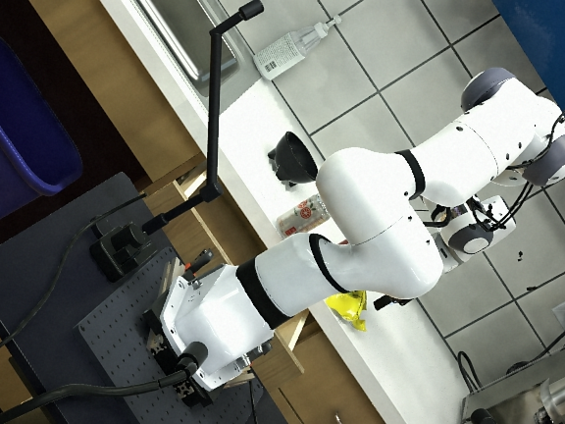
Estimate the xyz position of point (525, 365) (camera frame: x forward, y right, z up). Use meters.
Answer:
(3.121, 0.581, -0.367)

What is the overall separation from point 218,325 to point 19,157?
2.673 ft

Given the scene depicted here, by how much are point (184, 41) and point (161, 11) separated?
0.288ft

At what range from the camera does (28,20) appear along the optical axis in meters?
2.967

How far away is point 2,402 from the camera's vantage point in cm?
280.0

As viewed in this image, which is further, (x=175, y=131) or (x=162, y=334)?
(x=175, y=131)

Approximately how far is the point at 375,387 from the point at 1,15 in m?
1.215

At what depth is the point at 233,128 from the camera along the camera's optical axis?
266.5cm

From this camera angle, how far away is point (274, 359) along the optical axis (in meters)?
2.400

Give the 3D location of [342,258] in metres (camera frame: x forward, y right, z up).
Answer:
(1.980, 0.092, -0.071)

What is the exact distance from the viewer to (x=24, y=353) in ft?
5.456

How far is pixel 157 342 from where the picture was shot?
1.936 meters

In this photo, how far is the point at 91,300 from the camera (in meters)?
1.901

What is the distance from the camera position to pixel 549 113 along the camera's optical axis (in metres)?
2.108

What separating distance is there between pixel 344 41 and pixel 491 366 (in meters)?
0.881

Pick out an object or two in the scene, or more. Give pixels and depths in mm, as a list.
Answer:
- clear soap pump bottle (293, 40): 3024 mm
- black bowl (286, 161): 2719 mm

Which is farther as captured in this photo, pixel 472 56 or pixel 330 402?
pixel 472 56

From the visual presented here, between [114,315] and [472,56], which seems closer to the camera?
[114,315]
